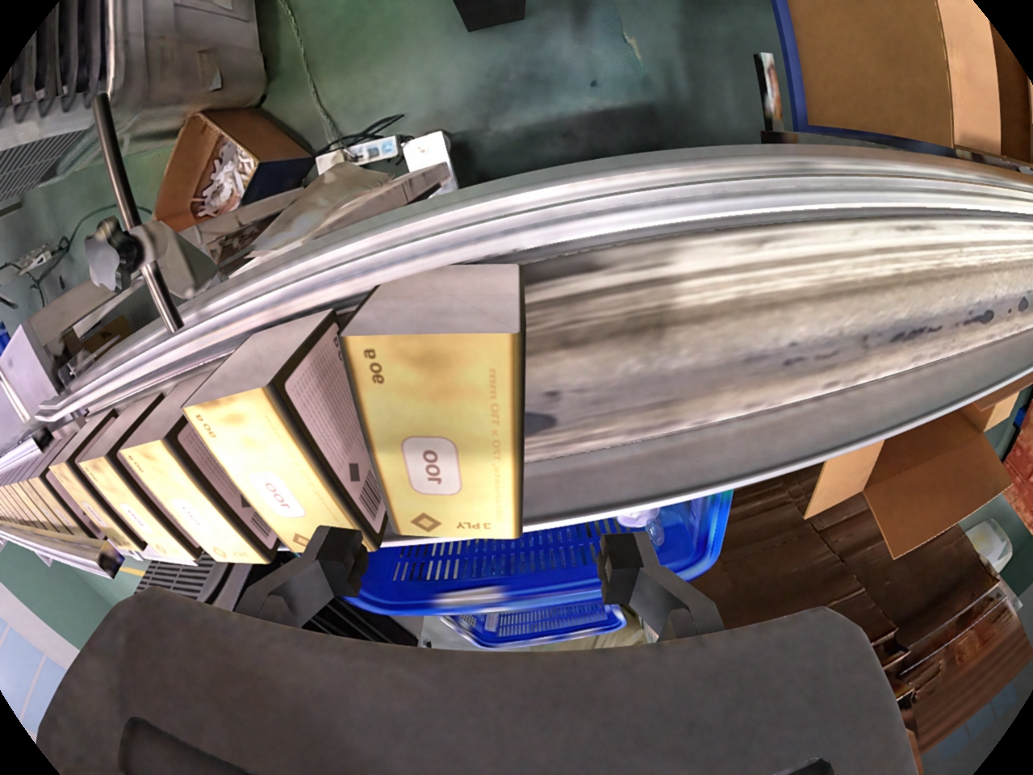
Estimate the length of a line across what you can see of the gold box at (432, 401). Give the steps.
Actual size: about 6.8 cm
Endpoints: (352, 401), (525, 401)
Apparent size = 525 - 352 = 173 px
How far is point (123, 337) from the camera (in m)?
1.139
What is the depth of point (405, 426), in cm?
16.1
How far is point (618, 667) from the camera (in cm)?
6.9
